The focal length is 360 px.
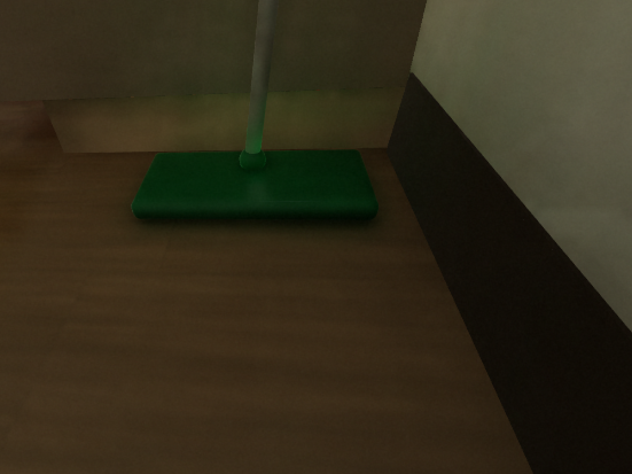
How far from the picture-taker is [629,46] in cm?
18.5

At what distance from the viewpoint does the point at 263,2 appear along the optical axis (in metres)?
0.285

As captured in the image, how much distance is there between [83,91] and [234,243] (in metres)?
0.282

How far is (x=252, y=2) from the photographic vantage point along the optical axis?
1.135ft

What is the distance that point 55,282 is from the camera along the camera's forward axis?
276mm

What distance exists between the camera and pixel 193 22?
0.347m

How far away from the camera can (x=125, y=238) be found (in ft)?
1.064

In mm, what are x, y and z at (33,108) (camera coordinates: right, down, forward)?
(-513, -234, 521)

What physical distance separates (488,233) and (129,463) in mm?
272

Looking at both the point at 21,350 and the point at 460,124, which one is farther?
the point at 460,124

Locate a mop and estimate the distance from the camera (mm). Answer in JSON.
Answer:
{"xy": [271, 178], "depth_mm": 378}

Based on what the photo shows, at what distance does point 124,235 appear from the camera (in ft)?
1.071

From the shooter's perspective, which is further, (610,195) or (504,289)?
(504,289)

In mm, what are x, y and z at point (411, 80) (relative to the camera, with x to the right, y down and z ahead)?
(89, -171, 411)

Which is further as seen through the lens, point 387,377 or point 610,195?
point 387,377

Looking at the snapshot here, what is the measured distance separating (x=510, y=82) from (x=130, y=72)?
36.9cm

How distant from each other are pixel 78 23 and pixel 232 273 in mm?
325

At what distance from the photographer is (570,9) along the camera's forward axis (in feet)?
0.699
